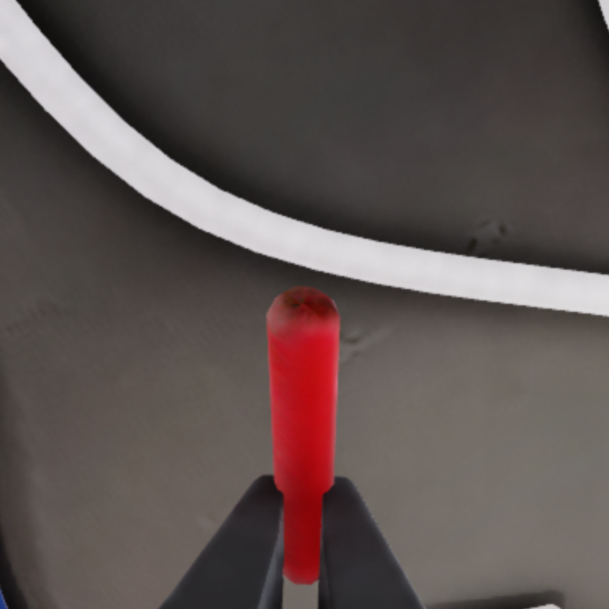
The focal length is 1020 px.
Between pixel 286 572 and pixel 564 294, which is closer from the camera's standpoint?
pixel 286 572

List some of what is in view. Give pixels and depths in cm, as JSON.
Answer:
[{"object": "curved white pipe cleaner", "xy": [52, 85], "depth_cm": 14.6}]

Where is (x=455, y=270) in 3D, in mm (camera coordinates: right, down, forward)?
(25, -6, 165)

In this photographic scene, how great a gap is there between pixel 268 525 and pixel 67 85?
0.078 metres

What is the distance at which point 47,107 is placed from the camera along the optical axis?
0.148 metres

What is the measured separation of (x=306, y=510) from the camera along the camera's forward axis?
108 mm

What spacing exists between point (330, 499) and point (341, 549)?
13 millimetres

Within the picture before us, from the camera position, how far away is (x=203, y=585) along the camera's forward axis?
0.276ft

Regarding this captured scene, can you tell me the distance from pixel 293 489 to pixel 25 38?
78mm

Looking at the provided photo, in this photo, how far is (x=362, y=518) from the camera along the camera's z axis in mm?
99

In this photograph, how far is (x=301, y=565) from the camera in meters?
0.118

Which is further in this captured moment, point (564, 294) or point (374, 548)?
point (564, 294)

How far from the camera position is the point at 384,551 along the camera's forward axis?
0.092 metres

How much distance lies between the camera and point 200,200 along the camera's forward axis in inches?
6.15

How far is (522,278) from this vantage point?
0.166 m

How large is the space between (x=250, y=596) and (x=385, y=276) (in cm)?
8.8

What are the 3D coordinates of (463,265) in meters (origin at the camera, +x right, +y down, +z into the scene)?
(0.026, -0.006, 0.165)
